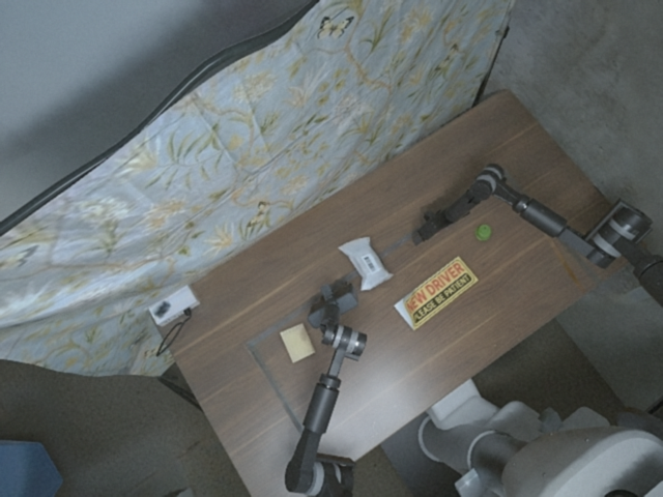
Which is further into the scene, pixel x=226, y=217 or the white package at x=364, y=266?
The white package at x=364, y=266
Which is the closer of the two, pixel x=487, y=387 or the white power socket box at x=173, y=304?
The white power socket box at x=173, y=304
camera to pixel x=426, y=184 distance pls
5.4 ft
Tell me the distance between the white power socket box at x=173, y=304 and pixel x=426, y=184.
3.0 ft
Can you tell how far pixel x=516, y=462 is from the camera?
3.4 ft
If you measured straight from pixel x=610, y=171 to the white package at x=364, y=266 with a ruler, what would you get?
2.8 ft
How far from the camera would you say pixel x=215, y=152 is?
3.1 ft
